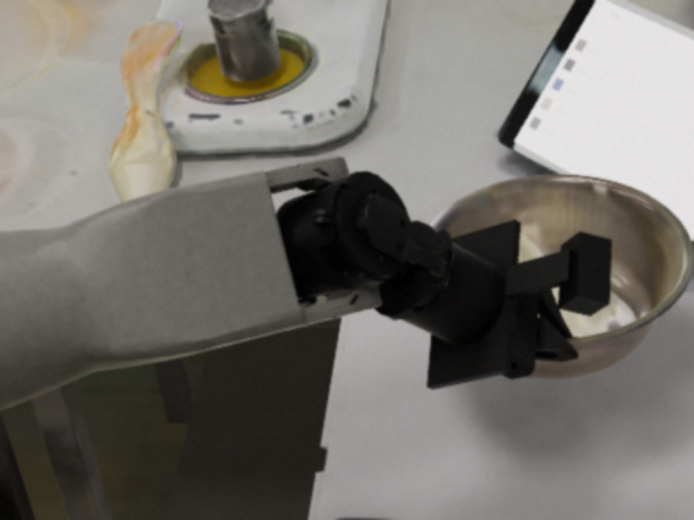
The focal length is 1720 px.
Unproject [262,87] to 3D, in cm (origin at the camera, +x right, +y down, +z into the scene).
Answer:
(-8.0, -16.3, 162.4)

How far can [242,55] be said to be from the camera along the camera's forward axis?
159.4 centimetres

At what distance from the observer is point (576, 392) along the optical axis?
1.279 meters

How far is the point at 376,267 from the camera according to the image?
995 millimetres

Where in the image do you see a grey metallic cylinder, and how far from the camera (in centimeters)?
(236, 64), 160.2 centimeters

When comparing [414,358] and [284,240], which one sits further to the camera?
[414,358]

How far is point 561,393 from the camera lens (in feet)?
4.197

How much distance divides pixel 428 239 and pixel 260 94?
0.570 m

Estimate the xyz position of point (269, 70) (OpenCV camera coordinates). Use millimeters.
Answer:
(-72, -178, 1613)

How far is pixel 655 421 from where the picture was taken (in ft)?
4.084

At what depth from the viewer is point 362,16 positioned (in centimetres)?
168.8

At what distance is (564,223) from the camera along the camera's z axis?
4.254ft

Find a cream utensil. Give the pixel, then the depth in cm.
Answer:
(149, 150), 154.3 cm

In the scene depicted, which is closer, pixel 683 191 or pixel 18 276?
pixel 18 276

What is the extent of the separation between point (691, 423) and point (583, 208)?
17.9cm

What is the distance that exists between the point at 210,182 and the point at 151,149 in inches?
23.06

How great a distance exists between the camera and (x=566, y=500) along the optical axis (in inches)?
46.98

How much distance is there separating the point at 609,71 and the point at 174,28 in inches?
16.80

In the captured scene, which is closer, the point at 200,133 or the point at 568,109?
the point at 568,109
